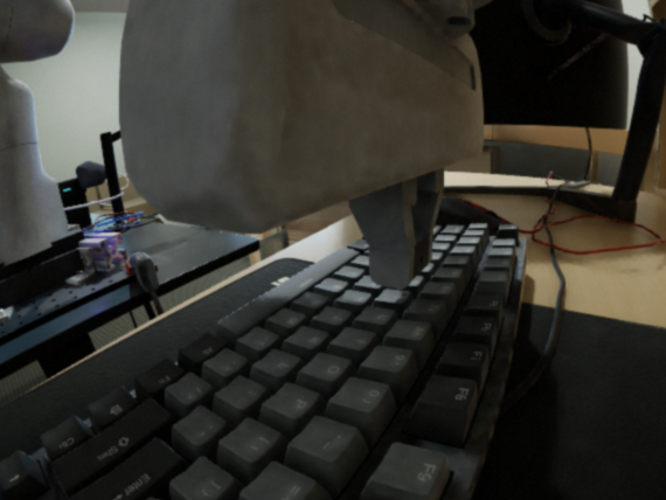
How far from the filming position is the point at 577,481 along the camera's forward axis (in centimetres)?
7.4

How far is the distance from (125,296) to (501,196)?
56.8cm

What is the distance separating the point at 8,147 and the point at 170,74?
1.478 feet

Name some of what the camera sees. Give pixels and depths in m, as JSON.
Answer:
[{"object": "black cable", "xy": [508, 402], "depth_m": 0.114}]

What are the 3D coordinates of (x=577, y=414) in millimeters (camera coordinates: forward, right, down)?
(102, 102, 68)

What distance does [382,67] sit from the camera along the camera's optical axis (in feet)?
0.23

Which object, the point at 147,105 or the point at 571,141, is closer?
the point at 147,105

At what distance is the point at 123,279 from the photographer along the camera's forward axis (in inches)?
13.78

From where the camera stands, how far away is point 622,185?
0.33 meters

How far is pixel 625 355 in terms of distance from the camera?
0.12 m

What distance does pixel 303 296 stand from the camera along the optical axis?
0.559ft

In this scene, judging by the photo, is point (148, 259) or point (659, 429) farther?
point (148, 259)

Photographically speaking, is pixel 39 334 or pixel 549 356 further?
pixel 39 334

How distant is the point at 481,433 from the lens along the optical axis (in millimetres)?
80

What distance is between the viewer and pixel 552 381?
0.408 feet

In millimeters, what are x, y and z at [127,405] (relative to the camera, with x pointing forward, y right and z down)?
(98, -75, 56)

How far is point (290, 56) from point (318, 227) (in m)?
2.05

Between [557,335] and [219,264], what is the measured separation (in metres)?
0.39
